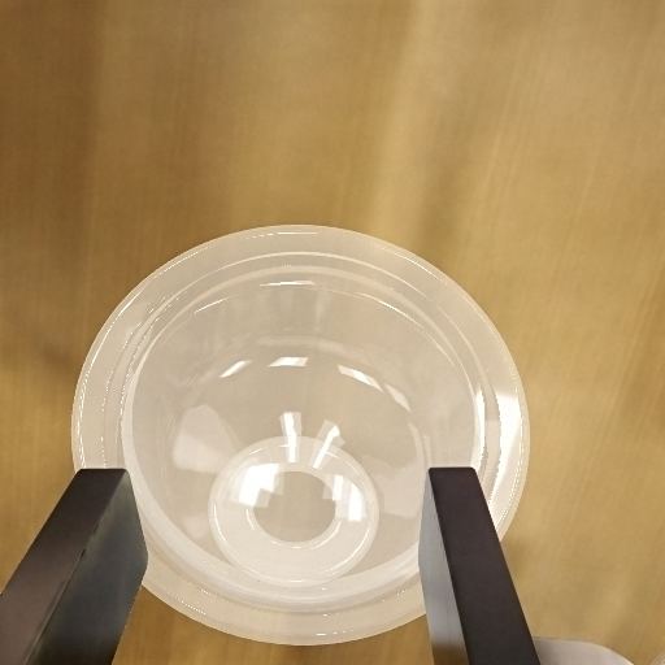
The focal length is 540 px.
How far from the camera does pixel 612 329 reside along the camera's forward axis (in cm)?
11.3

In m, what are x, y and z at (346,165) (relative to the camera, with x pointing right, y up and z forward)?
(0.003, 0.033, 0.105)

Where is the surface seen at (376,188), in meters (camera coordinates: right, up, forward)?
(0.009, 0.028, 0.106)

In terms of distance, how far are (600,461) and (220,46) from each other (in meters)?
0.118

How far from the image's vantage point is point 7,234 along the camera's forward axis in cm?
10.9

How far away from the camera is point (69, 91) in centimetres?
10.2

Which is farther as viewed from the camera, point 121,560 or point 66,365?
point 66,365

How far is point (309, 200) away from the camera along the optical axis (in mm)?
107

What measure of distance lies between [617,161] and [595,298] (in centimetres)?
2.7

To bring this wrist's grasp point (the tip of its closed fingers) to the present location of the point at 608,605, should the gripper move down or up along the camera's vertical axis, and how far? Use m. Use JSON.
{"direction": "down", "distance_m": 0.038}

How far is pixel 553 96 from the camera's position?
0.333 ft

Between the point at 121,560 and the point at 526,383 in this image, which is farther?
the point at 526,383

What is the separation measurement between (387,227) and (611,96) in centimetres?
4.8

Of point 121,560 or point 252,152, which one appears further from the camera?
point 252,152

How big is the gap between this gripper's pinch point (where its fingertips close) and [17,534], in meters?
0.079

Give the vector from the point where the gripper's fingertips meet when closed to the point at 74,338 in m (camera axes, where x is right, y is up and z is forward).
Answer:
(-0.047, 0.028, 0.026)

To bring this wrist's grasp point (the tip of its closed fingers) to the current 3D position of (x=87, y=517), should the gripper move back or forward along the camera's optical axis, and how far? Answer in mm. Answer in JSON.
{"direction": "back", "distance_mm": 17}

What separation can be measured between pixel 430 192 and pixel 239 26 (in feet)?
0.154

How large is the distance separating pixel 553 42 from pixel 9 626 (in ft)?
0.398

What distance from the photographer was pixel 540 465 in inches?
4.79

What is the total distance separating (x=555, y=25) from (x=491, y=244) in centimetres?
4.1

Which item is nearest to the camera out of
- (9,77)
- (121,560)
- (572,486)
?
(121,560)

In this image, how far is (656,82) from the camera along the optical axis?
0.101 m

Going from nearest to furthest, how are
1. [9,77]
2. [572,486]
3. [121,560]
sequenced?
[121,560]
[9,77]
[572,486]

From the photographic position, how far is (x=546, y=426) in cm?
11.9

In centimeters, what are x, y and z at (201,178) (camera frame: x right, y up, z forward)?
(-2.6, 3.0, 10.6)

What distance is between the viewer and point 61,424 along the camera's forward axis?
0.119m
